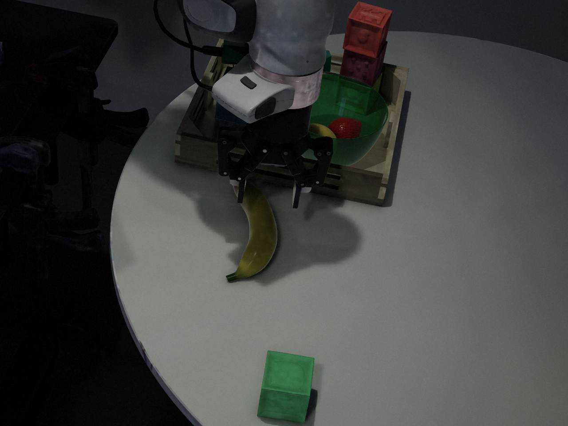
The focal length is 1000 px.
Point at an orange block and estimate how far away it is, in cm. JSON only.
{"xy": [367, 30], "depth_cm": 145.1}
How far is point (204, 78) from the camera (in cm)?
148.2
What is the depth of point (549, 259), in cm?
135.6
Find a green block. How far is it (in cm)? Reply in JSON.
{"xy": [285, 374], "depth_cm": 109.8}
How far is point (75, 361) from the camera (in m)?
1.999
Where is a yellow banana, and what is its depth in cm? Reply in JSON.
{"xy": [261, 250], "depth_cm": 126.2}
